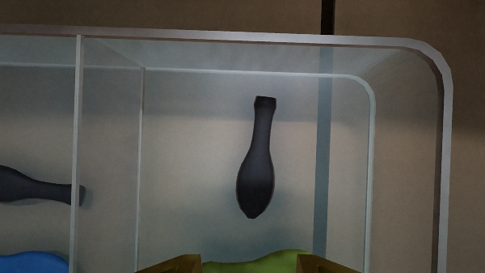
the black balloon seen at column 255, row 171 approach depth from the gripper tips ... 4.0 cm.
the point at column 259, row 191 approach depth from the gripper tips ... 3.7 cm.
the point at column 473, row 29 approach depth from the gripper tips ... 7.3 cm.
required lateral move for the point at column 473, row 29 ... Right.
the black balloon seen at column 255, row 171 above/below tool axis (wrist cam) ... Up 0.7 cm.
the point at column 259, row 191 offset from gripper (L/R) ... Right 0.3 cm.
